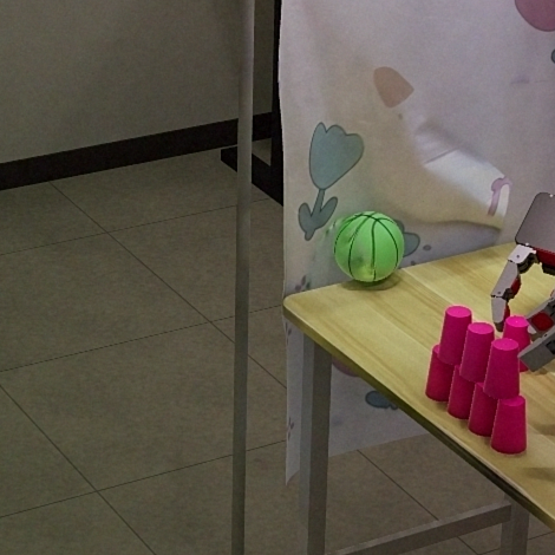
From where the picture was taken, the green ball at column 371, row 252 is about 3.97 m away.
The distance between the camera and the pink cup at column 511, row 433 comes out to 3.49 m.
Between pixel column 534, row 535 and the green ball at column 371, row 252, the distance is 0.98 m.
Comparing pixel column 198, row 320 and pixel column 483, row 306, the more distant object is pixel column 198, row 320.
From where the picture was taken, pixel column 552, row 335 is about 3.37 m away.
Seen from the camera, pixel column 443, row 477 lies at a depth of 4.85 m.
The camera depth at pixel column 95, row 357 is 5.32 m.
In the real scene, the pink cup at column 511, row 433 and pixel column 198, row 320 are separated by 2.11 m, point to point.
